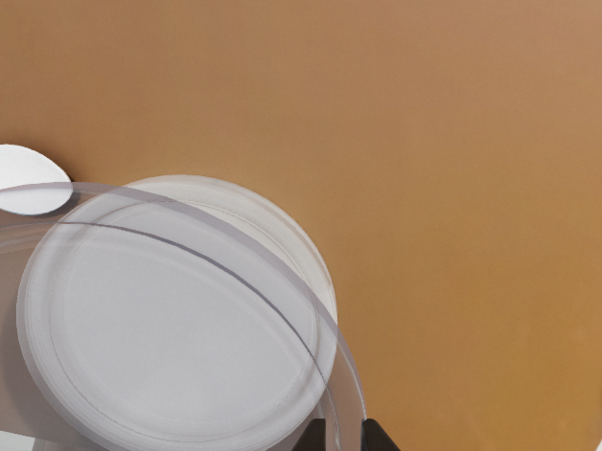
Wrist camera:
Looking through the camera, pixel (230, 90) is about 16.6 centimetres away.
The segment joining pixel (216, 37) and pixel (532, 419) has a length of 20.7 centimetres.
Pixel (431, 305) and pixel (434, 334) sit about 1.4 centimetres from each other.
